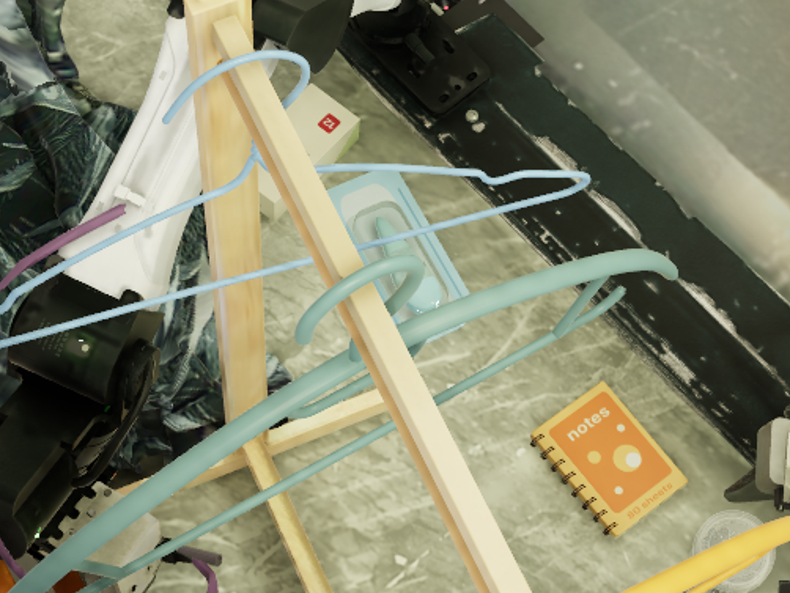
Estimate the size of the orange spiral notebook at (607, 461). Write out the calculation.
True size ≈ 10.3 cm
Opposite edges: (564, 409), (650, 512)
Size in pixels = sqrt((650 - 564)^2 + (512 - 409)^2) = 134 px
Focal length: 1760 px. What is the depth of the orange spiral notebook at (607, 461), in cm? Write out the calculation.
Distance from the camera = focal length * true size / size in pixels = 1760 * 10.3 / 134 = 135.3 cm
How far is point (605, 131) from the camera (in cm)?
150.0
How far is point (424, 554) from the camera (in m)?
1.304
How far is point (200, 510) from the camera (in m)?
1.293
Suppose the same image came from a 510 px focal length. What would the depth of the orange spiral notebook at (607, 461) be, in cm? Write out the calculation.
Distance from the camera = focal length * true size / size in pixels = 510 * 10.3 / 134 = 39.2 cm
